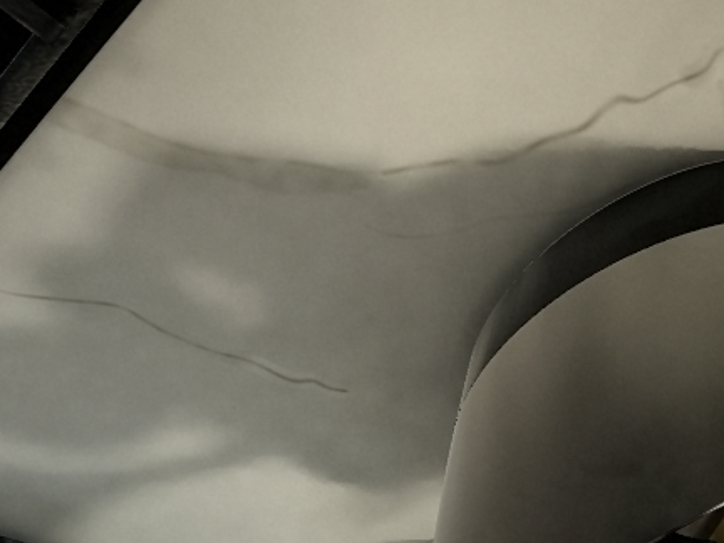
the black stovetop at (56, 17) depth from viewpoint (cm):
31
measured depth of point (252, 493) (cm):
52
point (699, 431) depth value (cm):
26
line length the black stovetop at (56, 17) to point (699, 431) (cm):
22
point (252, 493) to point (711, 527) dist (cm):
29
